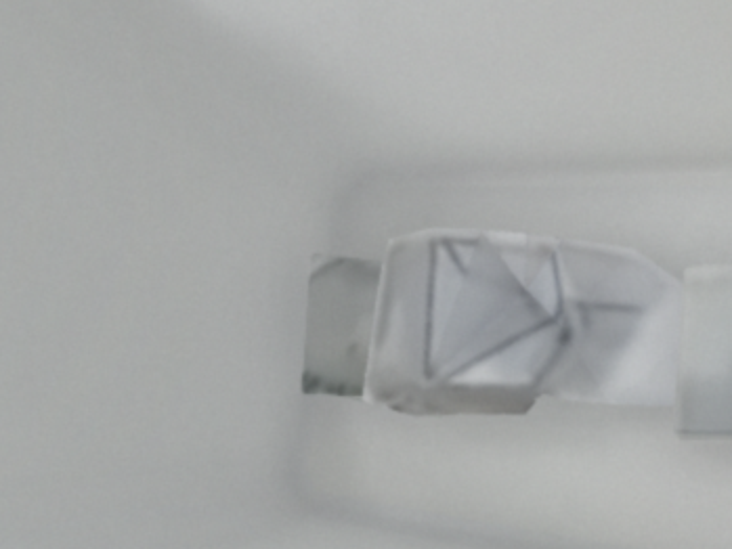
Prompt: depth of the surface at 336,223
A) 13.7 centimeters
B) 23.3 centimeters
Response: A)

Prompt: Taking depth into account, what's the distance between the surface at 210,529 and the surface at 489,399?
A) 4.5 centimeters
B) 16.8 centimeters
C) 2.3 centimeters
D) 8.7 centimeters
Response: A)

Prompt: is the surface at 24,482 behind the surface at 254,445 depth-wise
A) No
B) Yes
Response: A)

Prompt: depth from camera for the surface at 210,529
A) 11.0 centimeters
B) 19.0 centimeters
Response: A)

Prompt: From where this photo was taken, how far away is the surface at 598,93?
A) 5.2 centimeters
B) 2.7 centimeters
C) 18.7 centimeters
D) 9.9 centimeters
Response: D)

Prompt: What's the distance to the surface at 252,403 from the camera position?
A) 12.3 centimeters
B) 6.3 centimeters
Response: A)

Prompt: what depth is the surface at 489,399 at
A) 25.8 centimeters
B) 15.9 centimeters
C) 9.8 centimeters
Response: C)

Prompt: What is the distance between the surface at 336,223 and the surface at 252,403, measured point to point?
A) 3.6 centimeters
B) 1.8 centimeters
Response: A)

